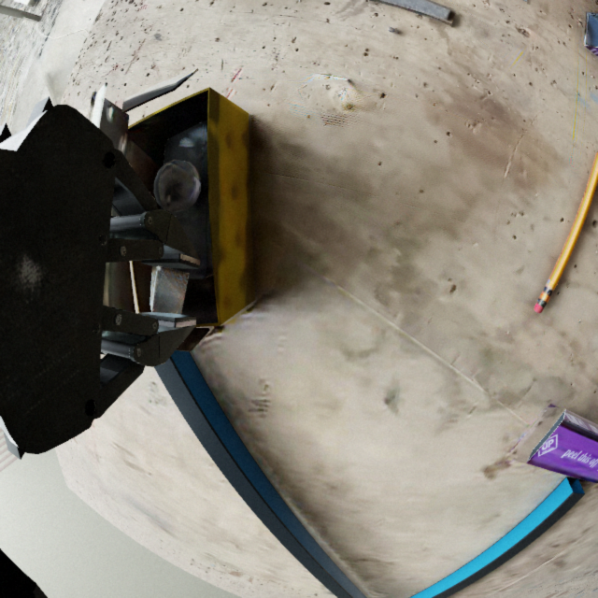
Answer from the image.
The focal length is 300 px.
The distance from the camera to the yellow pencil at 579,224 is six inches.
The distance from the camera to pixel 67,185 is two inches.
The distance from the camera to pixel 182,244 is five inches.
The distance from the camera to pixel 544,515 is eight inches.
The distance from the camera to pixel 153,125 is six inches.
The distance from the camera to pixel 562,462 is seven inches.
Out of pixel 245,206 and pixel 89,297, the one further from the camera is pixel 245,206.
